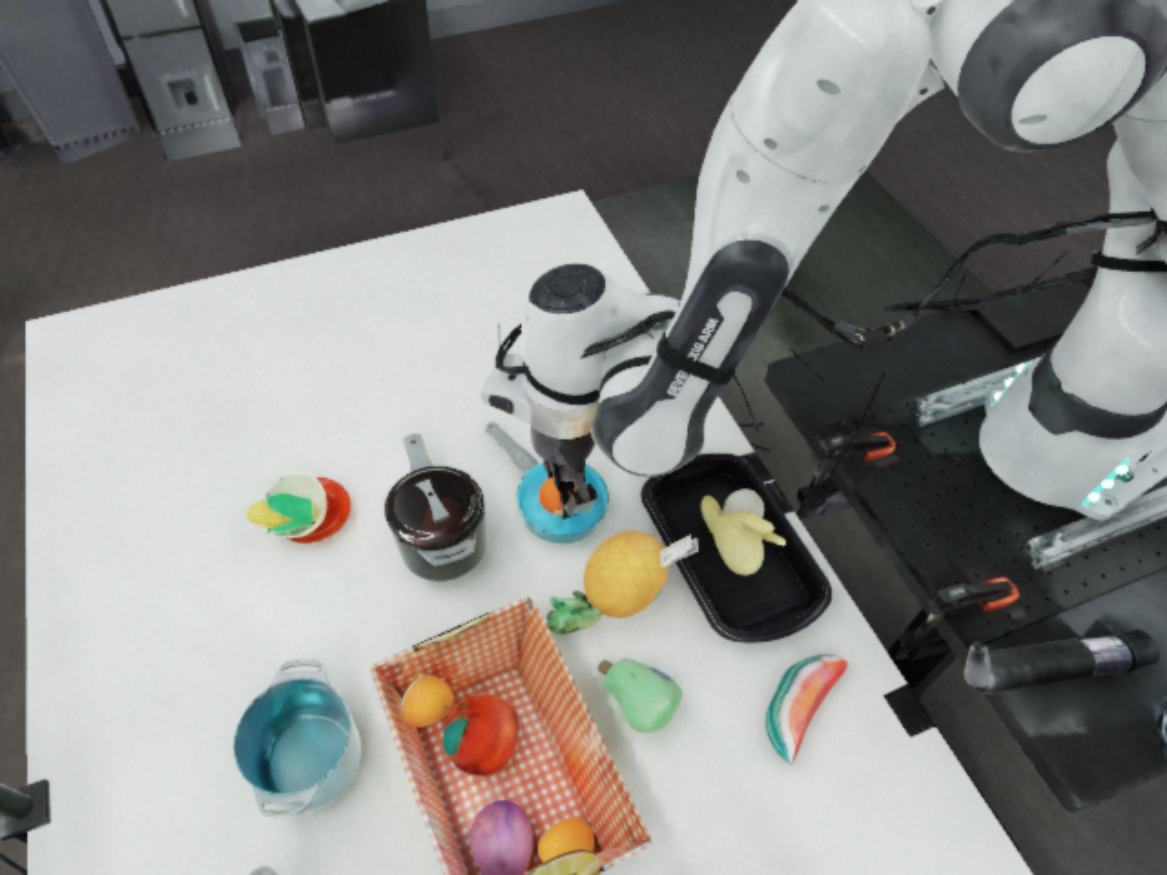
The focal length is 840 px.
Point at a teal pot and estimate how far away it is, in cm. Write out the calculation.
Position in the image: (276, 748)
Opposite edges: (268, 687), (326, 803)
Size in pixels = sqrt((326 - 268)**2 + (803 - 687)**2) = 130 px
True size ~ 12.7 cm
Distance from the camera = focal length * true size / size in pixels = 840 * 12.7 / 130 = 82.1 cm
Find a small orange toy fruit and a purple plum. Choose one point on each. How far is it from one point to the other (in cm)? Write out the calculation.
Small orange toy fruit: pixel (420, 700), depth ~ 82.6 cm
Purple plum: pixel (496, 843), depth ~ 77.2 cm
Difference in the image plane ~ 13.8 cm
Depth difference = 82.6 - 77.2 = 5.4 cm
Straight-line distance = sqrt(difference in the image plane**2 + depth difference**2) = sqrt(13.8**2 + 5.4**2) = 14.8 cm
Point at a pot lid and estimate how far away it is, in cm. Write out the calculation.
Position in the image: (454, 500)
Opposite edges: (384, 505), (481, 505)
Size in pixels = 481 - 384 = 97 px
True size ~ 11.1 cm
Distance from the camera = focal length * true size / size in pixels = 840 * 11.1 / 97 = 96.1 cm
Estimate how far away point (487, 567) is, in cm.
101.2
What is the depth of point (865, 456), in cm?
100.6
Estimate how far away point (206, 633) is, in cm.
96.2
